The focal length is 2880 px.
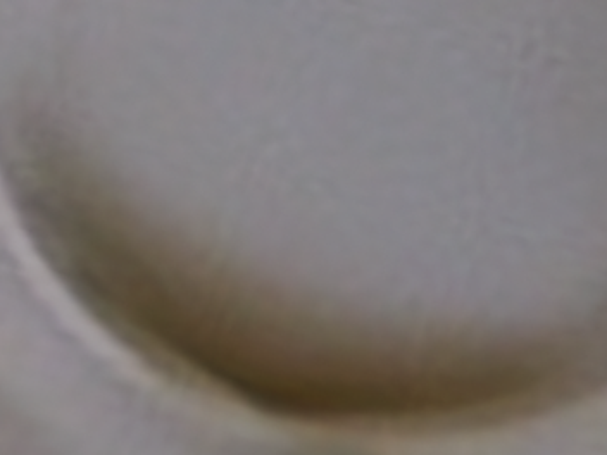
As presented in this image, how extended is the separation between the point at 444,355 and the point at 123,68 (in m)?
0.08

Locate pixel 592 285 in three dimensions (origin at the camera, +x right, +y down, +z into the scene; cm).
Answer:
(5.1, 1.0, 51.2)

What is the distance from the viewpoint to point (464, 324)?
511 millimetres

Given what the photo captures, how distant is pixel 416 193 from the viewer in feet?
1.70

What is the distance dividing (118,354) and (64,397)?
12mm

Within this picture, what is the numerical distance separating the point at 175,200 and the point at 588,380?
0.08 metres

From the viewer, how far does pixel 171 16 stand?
53.1 cm

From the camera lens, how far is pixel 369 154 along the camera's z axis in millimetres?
522

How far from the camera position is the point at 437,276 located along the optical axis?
51.4 centimetres

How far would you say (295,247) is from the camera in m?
0.52

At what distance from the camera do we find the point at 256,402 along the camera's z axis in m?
0.49

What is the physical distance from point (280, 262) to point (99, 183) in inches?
1.41

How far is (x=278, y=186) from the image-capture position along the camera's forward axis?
20.46 inches

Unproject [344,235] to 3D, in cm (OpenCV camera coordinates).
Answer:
(0.7, 0.1, 51.7)

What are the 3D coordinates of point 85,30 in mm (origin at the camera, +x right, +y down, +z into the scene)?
(-40, -36, 529)

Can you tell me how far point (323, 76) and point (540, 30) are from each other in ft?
0.13

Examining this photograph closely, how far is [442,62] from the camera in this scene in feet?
1.73
